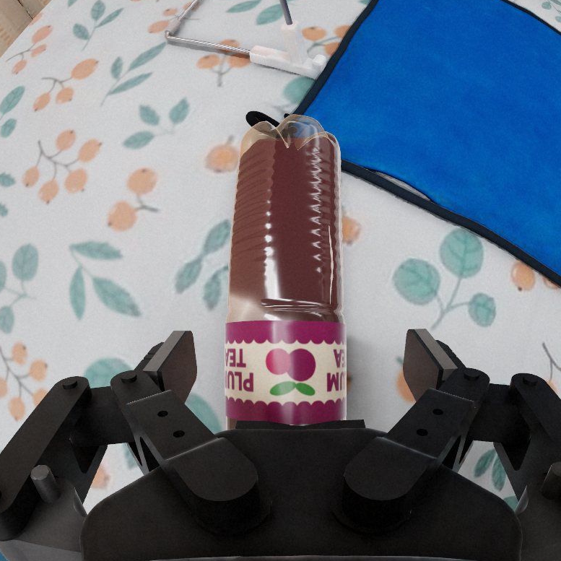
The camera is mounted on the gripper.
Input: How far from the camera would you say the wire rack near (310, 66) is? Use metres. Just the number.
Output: 0.250
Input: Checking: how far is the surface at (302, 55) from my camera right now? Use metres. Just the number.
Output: 0.244
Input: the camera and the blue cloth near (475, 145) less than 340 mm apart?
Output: yes
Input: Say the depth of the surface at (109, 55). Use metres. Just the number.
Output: 0.284
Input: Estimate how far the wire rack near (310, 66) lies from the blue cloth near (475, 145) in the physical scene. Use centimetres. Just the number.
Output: 13.8
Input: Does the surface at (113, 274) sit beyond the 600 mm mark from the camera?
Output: no
